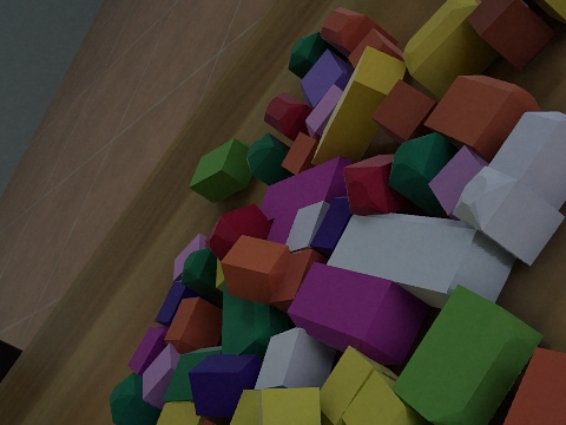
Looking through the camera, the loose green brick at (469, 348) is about 10.4 centimeters away.
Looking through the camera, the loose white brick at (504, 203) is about 11.1 centimeters away.
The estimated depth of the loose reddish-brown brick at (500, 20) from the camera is 13.6 centimeters.
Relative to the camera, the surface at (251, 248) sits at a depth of 15.5 centimeters.
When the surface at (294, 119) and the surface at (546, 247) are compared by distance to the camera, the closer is the surface at (546, 247).
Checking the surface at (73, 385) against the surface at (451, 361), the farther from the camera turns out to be the surface at (73, 385).
